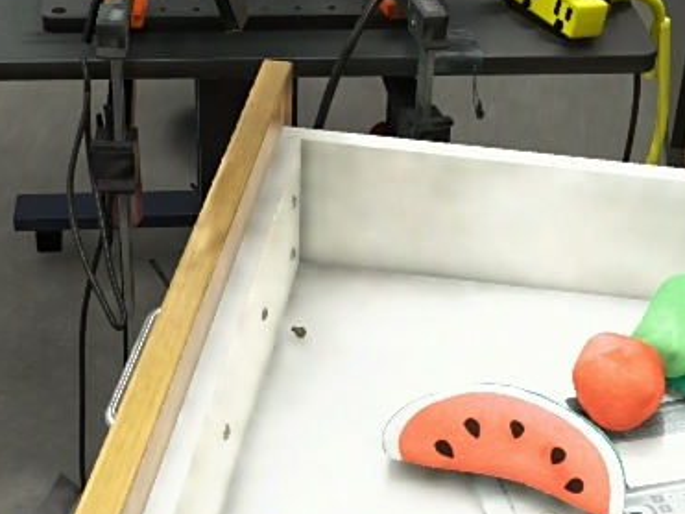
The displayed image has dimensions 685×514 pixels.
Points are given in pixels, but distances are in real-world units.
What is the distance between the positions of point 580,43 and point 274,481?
47.4cm

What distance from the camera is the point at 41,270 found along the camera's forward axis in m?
2.206

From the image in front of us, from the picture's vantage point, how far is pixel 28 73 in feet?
3.522

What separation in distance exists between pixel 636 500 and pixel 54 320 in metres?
1.421

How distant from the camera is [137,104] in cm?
262.8

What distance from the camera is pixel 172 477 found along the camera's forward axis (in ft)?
2.225

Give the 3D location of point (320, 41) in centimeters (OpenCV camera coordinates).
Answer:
(-1.6, -16.0, 111.1)

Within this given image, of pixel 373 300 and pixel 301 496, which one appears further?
pixel 373 300

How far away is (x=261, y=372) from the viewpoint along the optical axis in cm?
87.2

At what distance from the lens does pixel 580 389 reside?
836mm

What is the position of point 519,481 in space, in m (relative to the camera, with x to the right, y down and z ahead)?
(0.093, 0.118, 0.787)

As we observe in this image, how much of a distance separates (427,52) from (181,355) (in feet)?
1.442

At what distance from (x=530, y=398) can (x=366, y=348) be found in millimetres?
150

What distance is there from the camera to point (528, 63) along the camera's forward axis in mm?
1108

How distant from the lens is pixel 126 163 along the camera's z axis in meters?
1.081
